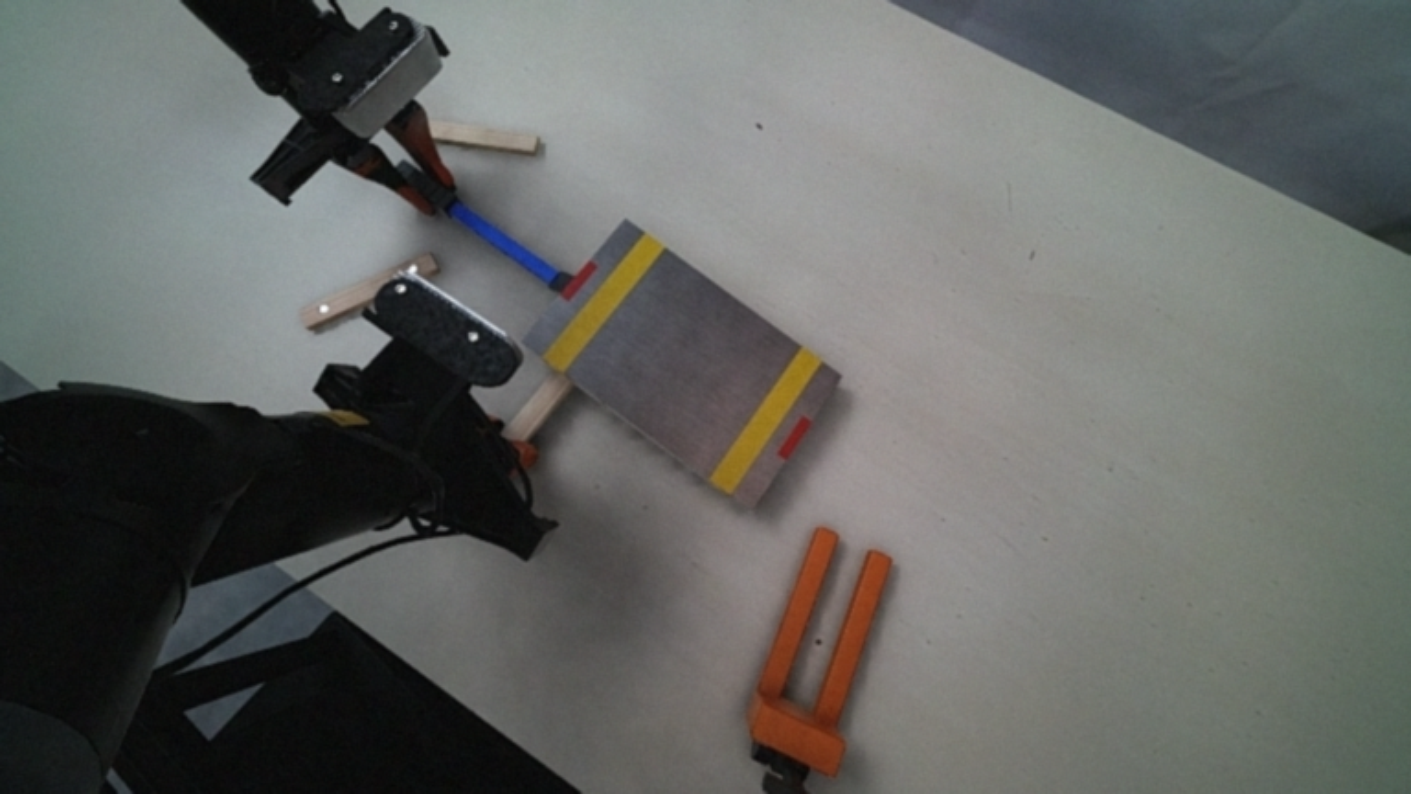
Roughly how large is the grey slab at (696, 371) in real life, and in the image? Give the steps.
Actual size: about 20.0 cm
Edge pixels: (571, 280), (796, 444)
Size in pixels = sqrt((796 - 571)^2 + (444 - 280)^2) = 278 px
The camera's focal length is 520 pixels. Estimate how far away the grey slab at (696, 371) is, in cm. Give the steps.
Distance from the camera = focal length * actual size / size in pixels = 520 * 20.0 / 278 = 37.4 cm
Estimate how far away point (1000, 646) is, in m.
0.364
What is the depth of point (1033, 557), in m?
0.379
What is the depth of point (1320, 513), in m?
0.390
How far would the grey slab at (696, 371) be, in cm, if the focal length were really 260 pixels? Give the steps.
Distance from the camera = focal length * actual size / size in pixels = 260 * 20.0 / 278 = 18.7 cm
